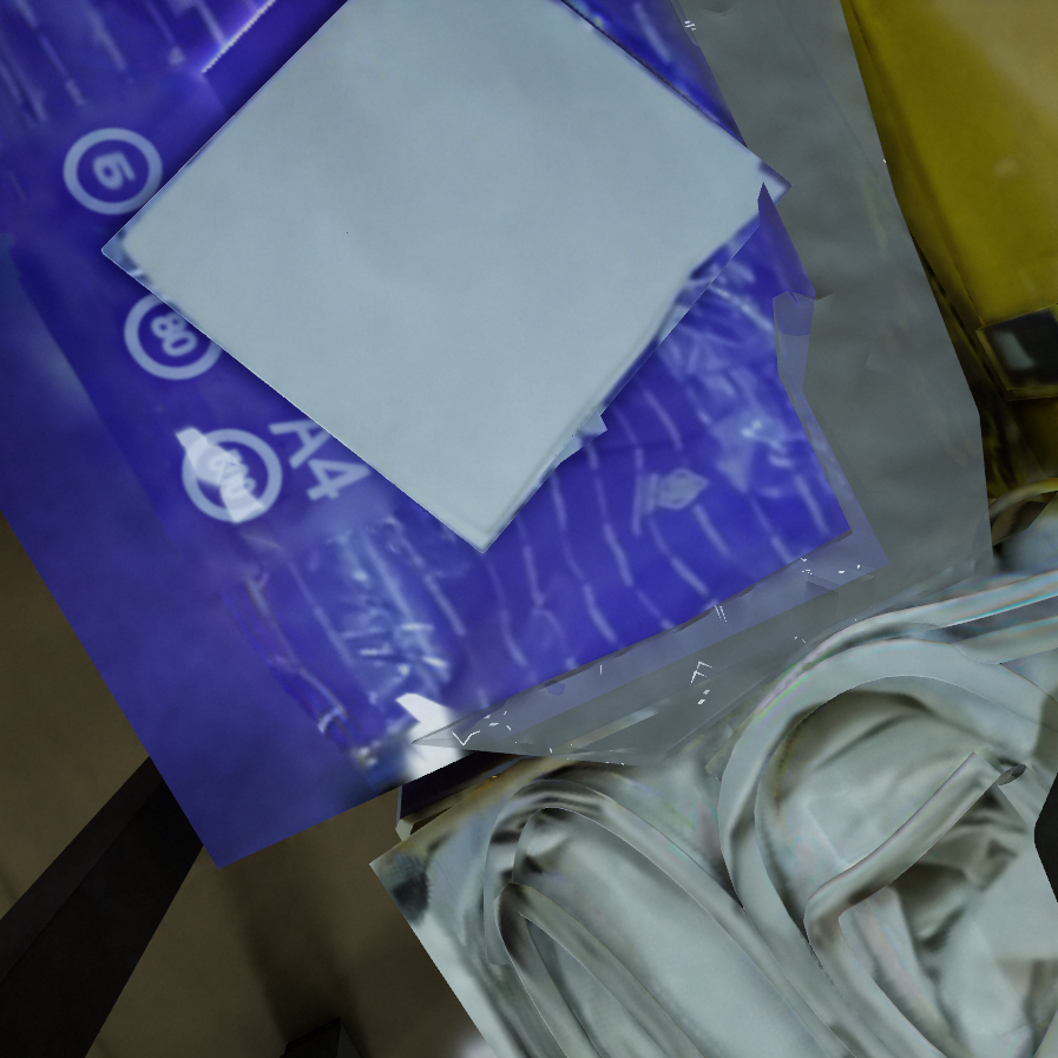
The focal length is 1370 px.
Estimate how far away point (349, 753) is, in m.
0.59
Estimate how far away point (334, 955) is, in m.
1.04
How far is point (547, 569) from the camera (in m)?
0.59
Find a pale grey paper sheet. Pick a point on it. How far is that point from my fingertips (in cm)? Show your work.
Where the fingertips would meet: at (483, 716), depth ≈ 10.1 cm
Pale grey paper sheet: at (491, 282), depth ≈ 57.7 cm
Forward = object depth − fingertip depth = 57.7 − 10.1 = 47.6 cm
Right of the fingertips ≈ 1.3 cm
Down from the fingertips ≈ -14.3 cm
Distance = √(forward² + right² + down²) = √(47.6² + 1.3² + (-14.3)²) = 49.7 cm
